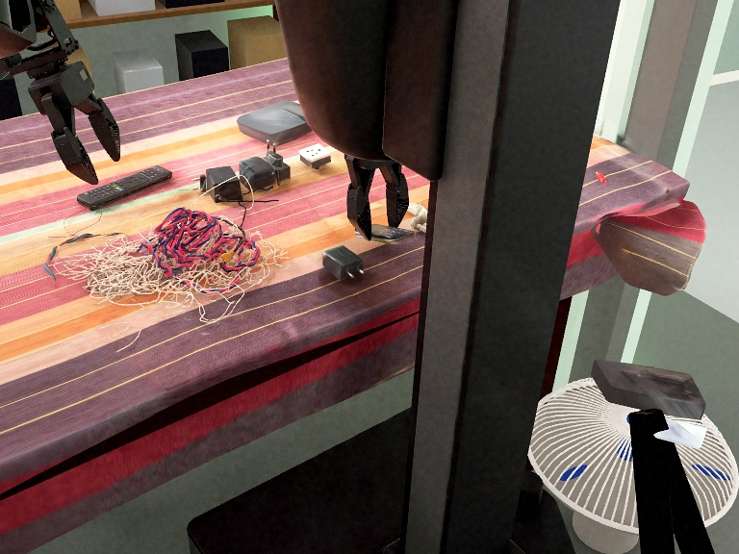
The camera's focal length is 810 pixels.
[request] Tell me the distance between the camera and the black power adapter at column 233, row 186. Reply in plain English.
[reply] Measured from the camera, the black power adapter at column 233, row 186 is 55.7 inches away.
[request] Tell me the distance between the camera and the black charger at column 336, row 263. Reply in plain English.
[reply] Measured from the camera, the black charger at column 336, row 263 is 48.5 inches away.
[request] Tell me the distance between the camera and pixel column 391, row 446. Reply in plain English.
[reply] Measured from the camera, pixel column 391, row 446 is 61.3 inches away.
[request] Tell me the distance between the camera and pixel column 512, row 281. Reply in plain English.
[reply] Measured from the camera, pixel column 512, row 281 is 35.2 inches away.
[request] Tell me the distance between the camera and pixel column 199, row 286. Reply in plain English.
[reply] Measured from the camera, pixel column 199, row 286 is 45.9 inches away.
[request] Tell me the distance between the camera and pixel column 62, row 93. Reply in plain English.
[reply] Measured from the camera, pixel column 62, row 93 is 43.6 inches away.
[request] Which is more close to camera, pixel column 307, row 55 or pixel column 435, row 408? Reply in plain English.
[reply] Looking at pixel column 307, row 55 and pixel column 435, row 408, what sits nearer the lens is pixel column 307, row 55.
